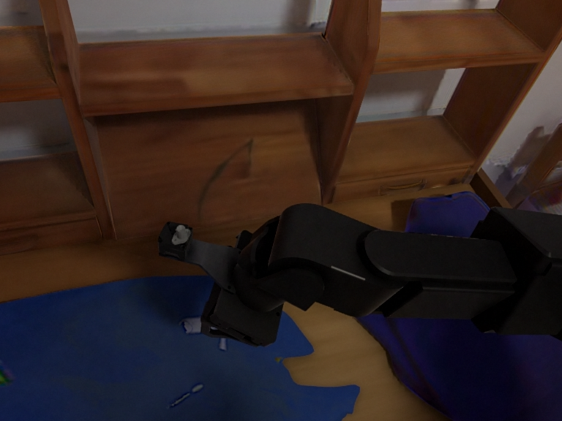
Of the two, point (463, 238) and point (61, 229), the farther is point (61, 229).
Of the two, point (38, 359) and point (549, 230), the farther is point (38, 359).
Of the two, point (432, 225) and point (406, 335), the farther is point (432, 225).
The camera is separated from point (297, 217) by 381 mm.
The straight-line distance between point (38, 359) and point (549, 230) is 565 mm.
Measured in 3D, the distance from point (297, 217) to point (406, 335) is 329 mm.
